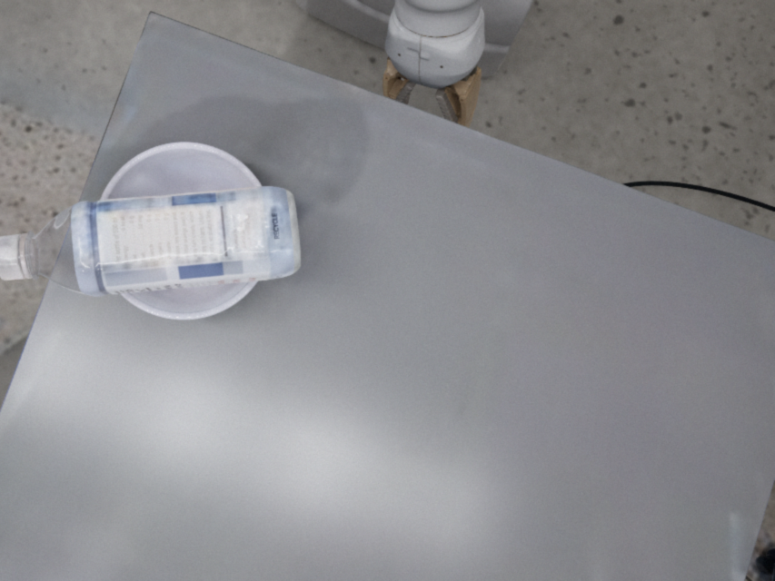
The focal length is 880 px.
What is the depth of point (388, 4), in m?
1.411
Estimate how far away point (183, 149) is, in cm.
63.9
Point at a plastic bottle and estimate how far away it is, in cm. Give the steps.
Position in the image: (192, 239)
Edges: (18, 255), (298, 231)
Size in pixels = √((298 - 18)² + (255 - 231)²) = 281 px
Actual size ≈ 18.4 cm
Depth = focal length × actual size / size in pixels = 880 × 18.4 / 281 = 57.6 cm
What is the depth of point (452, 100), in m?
0.895
